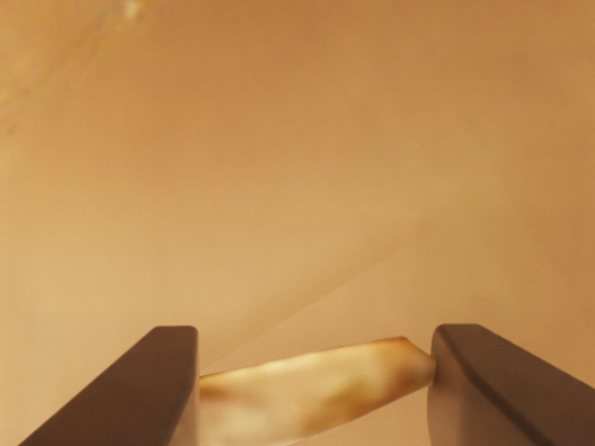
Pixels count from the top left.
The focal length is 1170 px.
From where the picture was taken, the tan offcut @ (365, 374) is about 10.7 cm away.
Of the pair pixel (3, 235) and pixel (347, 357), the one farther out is pixel (3, 235).
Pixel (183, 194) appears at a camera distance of 18.0 cm.
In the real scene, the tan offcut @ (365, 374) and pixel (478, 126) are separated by 7.9 cm, point to point.
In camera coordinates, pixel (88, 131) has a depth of 17.6 cm.
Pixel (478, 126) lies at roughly 17.8 cm from the camera.
